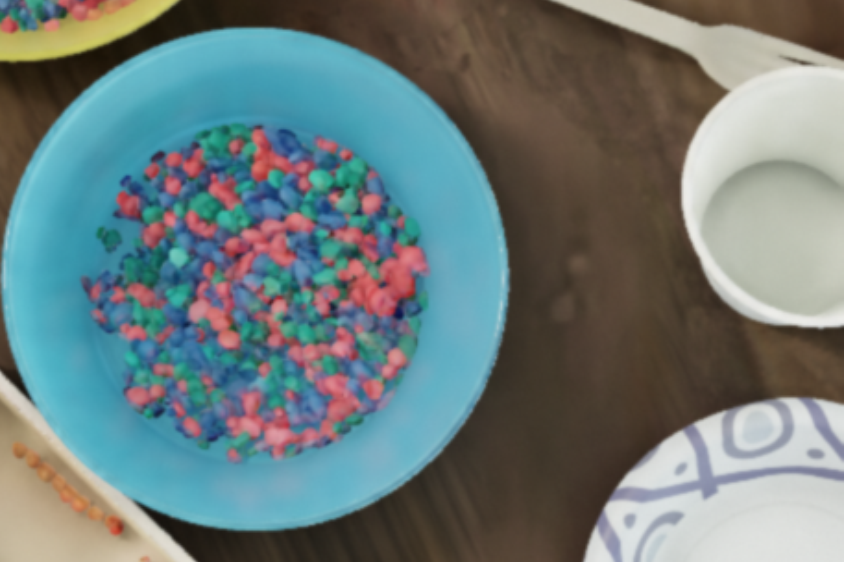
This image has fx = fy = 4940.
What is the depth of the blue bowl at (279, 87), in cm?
170.8
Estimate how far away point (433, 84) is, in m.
1.784
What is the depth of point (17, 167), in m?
1.784
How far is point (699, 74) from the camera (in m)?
1.781
